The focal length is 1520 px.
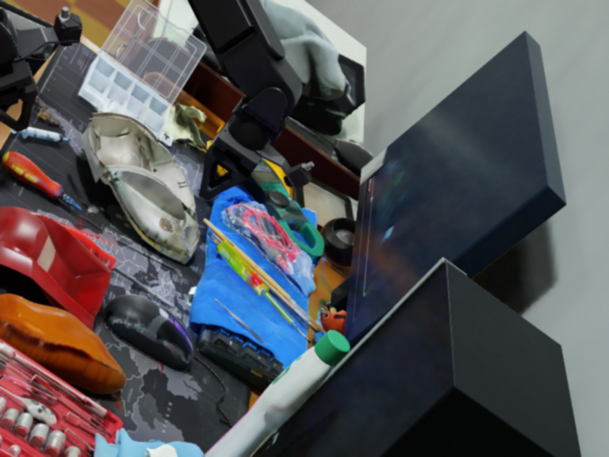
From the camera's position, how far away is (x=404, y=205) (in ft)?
6.788

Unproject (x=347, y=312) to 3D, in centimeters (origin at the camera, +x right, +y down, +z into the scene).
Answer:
(5.5, 10.8, 194.3)

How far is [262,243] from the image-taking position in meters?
2.026

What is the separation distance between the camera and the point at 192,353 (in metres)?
1.778

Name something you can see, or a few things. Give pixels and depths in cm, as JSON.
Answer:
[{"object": "white bottle", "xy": [334, 343], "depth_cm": 153.8}, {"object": "clear plastic parts organizer", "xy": [162, 57], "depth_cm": 223.0}, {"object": "yellow handled screwdriver", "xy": [240, 268], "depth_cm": 195.7}]

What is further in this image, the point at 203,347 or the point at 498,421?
the point at 203,347

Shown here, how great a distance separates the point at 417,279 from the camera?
1845 mm

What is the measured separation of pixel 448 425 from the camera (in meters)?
1.423

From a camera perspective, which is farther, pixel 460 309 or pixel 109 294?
pixel 109 294

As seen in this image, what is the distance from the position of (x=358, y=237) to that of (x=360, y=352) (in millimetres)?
482

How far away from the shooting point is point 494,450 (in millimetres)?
1434

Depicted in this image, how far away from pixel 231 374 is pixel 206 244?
25.0cm

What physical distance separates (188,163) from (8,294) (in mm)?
603

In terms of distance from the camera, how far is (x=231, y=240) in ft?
6.635

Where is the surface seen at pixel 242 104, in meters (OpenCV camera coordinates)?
(-0.084, -0.167, 2.046)

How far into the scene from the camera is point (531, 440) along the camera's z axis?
1.428m

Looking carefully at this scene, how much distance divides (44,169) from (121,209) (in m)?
0.116

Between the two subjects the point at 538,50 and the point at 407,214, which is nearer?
the point at 407,214
